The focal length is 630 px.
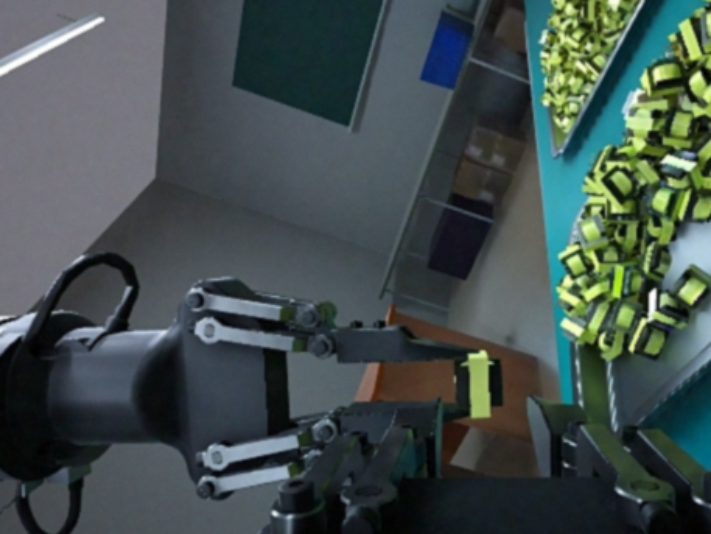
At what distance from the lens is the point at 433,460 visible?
16.8 cm

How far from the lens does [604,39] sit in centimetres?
71.9

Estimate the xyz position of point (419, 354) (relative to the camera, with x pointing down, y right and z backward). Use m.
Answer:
(0.036, 0.027, -0.253)

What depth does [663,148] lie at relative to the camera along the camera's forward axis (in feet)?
1.355

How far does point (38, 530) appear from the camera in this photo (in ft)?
1.157

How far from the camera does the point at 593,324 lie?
1.517 feet

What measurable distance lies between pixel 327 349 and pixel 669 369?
25.0cm

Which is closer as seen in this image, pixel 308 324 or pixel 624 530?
pixel 624 530

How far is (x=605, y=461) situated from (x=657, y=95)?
34.7 centimetres

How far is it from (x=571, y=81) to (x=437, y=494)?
725mm

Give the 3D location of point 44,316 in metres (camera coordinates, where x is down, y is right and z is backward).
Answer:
(0.021, -0.124, -0.277)

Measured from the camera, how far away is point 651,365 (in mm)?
405

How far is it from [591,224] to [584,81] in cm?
37.3

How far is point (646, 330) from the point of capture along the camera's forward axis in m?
0.389

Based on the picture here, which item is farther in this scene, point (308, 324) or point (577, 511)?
point (308, 324)

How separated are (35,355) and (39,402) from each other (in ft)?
0.068

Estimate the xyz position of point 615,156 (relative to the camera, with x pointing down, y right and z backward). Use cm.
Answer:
(-8.2, 19.2, -44.0)

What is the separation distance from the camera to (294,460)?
262mm

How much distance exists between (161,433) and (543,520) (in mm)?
197

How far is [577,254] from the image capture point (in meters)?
0.479
